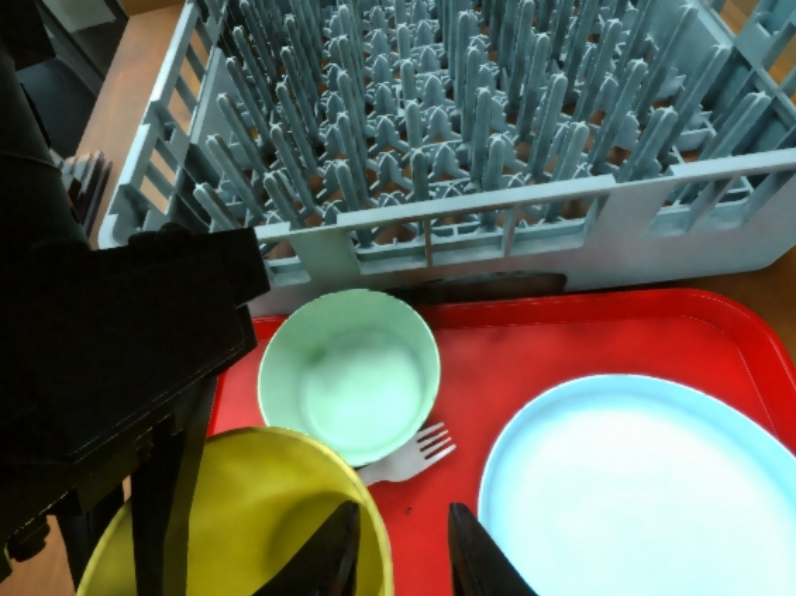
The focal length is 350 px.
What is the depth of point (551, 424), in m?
0.237
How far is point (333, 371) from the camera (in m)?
0.275
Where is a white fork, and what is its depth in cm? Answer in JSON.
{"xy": [389, 468], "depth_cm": 23.9}
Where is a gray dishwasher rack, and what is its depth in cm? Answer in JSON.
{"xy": [782, 197], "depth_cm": 20.5}
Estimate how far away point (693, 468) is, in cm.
21.5
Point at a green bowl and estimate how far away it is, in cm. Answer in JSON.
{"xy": [374, 369], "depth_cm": 27.1}
